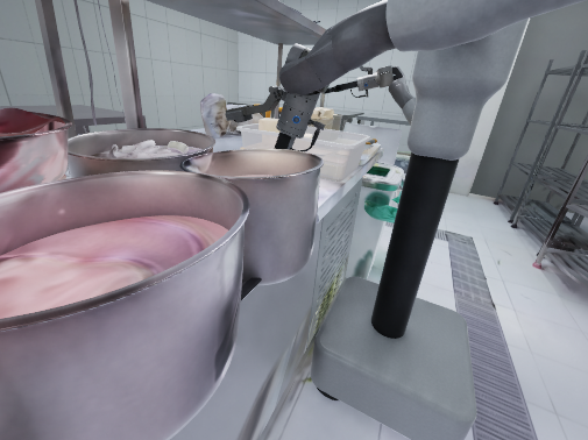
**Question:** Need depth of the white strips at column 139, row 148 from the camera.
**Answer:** 428 mm

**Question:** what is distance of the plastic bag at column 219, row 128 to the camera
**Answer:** 1184 mm

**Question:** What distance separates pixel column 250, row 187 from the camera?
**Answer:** 271 mm

